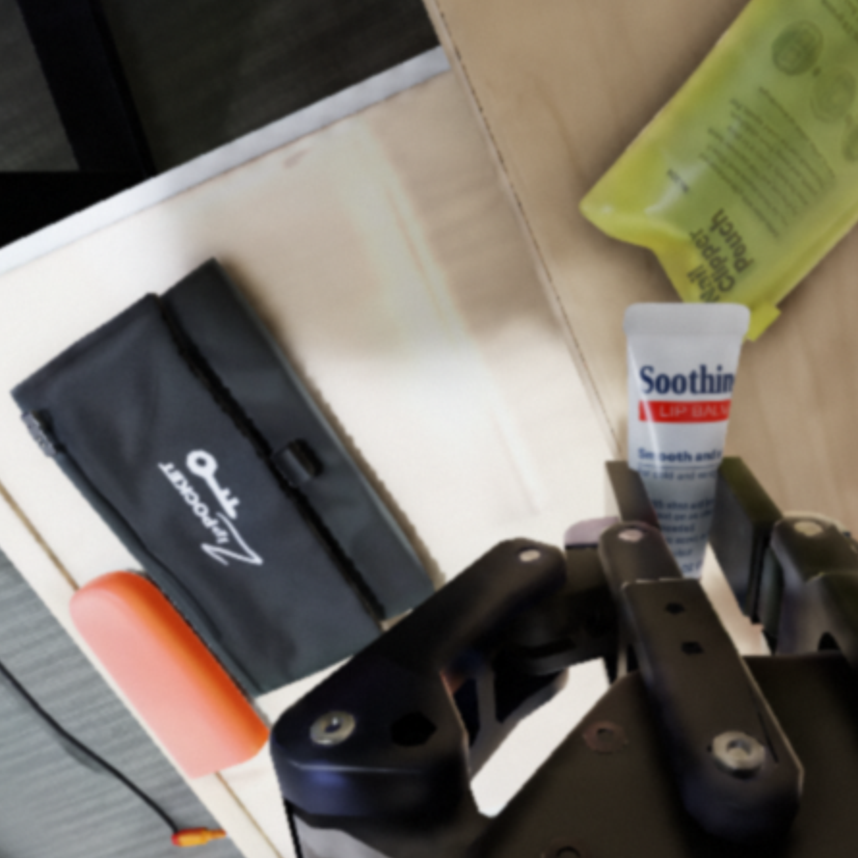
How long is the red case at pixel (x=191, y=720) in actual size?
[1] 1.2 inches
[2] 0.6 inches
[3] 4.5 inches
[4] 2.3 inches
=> [3]
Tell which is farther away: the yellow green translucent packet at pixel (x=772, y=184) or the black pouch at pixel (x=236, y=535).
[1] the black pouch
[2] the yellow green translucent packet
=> [1]
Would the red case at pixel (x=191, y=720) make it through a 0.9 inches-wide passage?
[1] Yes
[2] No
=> [2]
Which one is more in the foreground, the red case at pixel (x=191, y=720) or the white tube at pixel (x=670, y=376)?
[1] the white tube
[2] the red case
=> [1]
